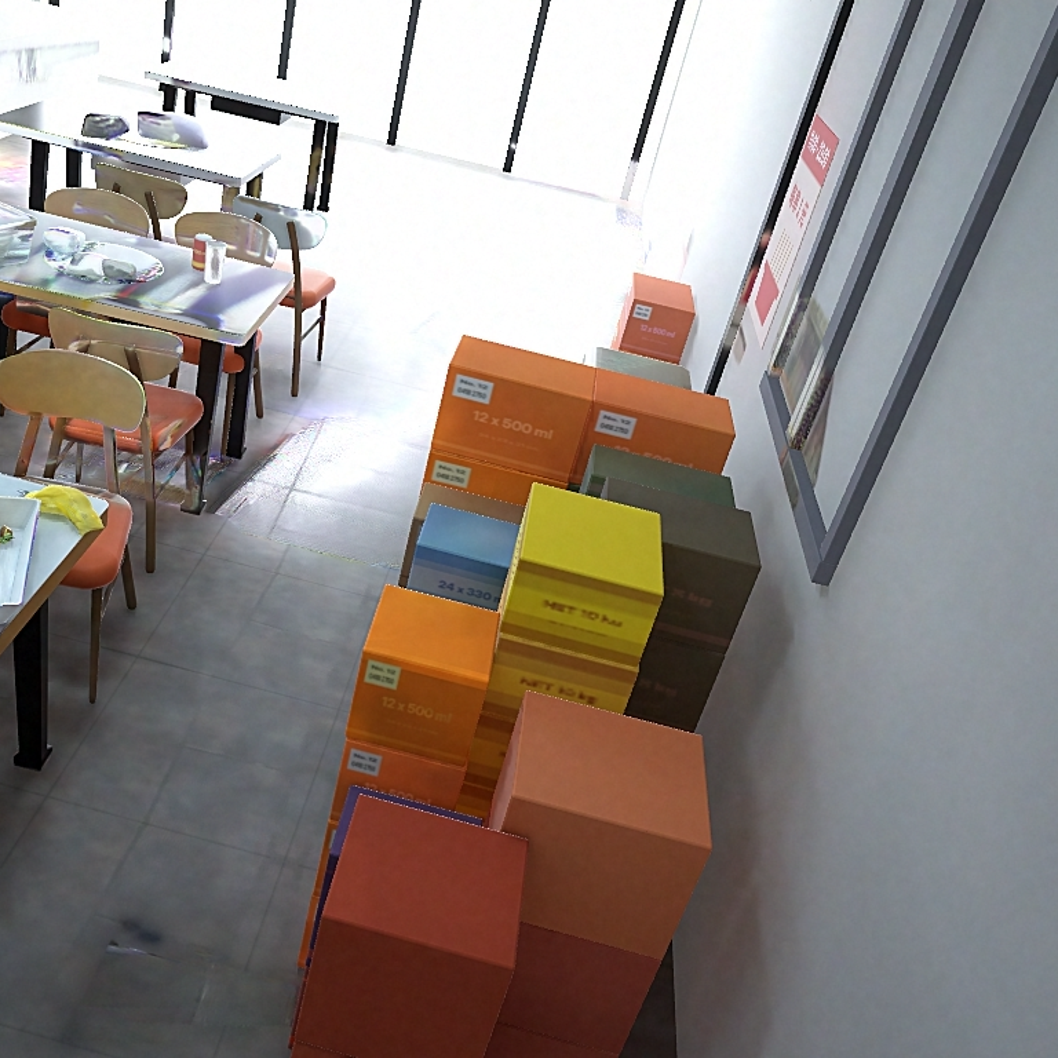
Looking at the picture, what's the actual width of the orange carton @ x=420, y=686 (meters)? 0.23
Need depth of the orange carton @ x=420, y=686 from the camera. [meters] 2.11
